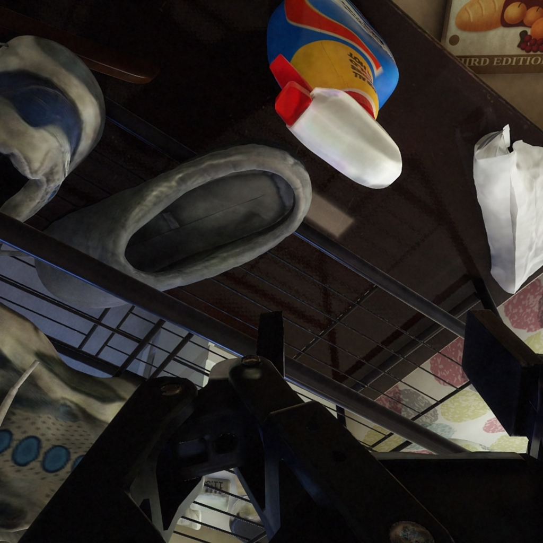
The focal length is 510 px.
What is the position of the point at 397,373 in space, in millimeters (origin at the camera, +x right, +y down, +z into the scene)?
(198, 159, 798)

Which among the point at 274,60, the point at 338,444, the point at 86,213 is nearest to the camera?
the point at 338,444

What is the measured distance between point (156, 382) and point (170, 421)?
1.5cm

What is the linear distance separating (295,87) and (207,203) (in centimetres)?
16.9

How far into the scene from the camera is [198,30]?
1.610ft

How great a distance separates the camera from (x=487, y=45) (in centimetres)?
58.6

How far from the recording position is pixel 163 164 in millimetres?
579

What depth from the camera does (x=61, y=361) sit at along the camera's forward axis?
30.8cm

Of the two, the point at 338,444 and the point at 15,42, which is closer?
the point at 338,444

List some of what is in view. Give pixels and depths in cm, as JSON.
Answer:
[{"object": "black metal shoe rack", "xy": [421, 434], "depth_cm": 36.1}, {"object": "grey slipper", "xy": [191, 232], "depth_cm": 43.4}]

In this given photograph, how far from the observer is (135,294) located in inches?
11.11

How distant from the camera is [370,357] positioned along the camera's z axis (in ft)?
2.549

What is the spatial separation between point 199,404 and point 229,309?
1.976ft

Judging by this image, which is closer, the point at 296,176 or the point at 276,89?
the point at 296,176

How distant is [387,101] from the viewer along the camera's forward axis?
0.532 metres

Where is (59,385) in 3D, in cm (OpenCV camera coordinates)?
(-12.2, 6.5, 29.3)

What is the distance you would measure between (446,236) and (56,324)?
157.5cm

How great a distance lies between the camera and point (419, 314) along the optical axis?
720mm
